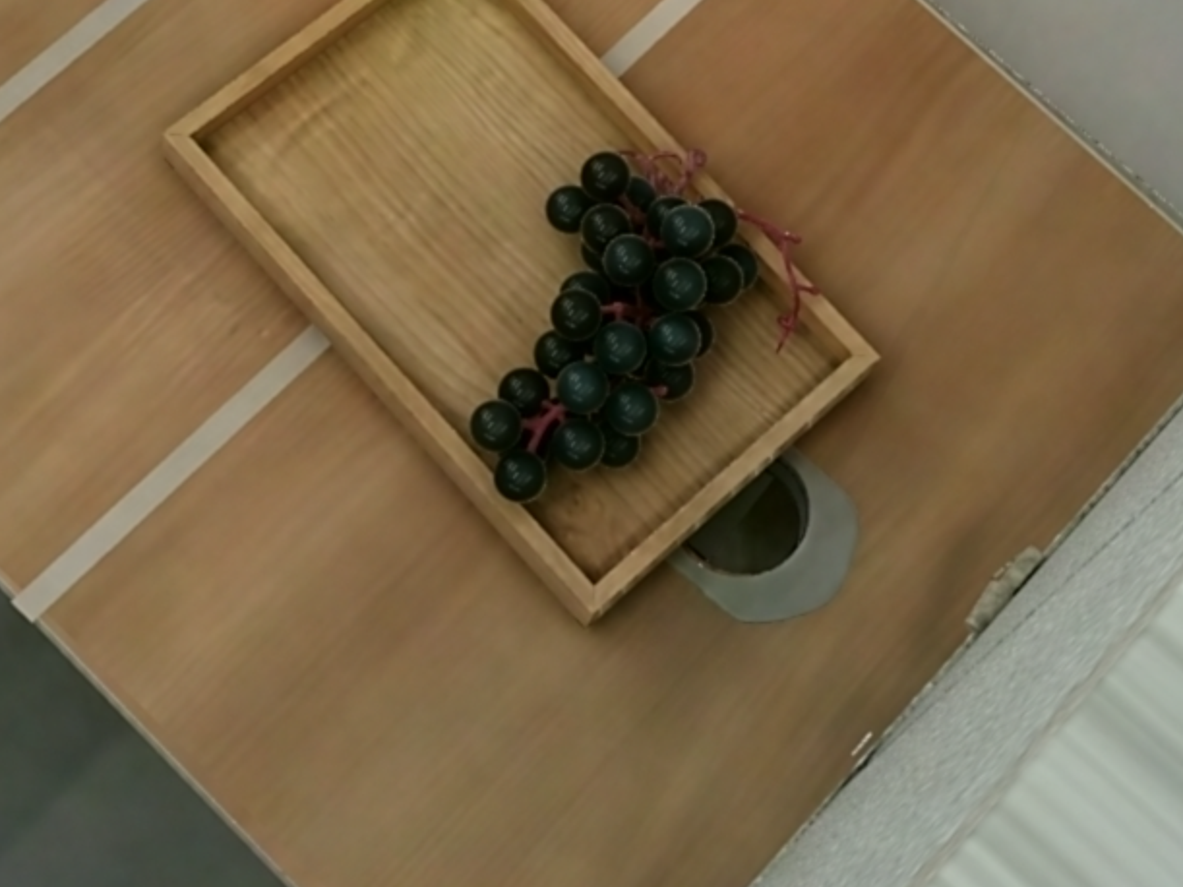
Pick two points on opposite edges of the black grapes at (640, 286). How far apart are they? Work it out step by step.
Physical size ~ 13.7 cm
Endpoints: (470, 414), (739, 213)
Size in the image = sqrt((739 - 470)**2 + (414 - 213)**2) = 336 px
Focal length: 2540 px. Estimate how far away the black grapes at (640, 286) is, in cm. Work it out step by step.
Distance = focal length * physical size / size in the image = 2540 * 13.7 / 336 = 103.6 cm
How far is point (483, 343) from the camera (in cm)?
101.2
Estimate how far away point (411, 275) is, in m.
1.020
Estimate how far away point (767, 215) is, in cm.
106.1
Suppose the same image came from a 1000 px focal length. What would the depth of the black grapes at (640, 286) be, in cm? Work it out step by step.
Distance = focal length * physical size / size in the image = 1000 * 13.7 / 336 = 40.8 cm
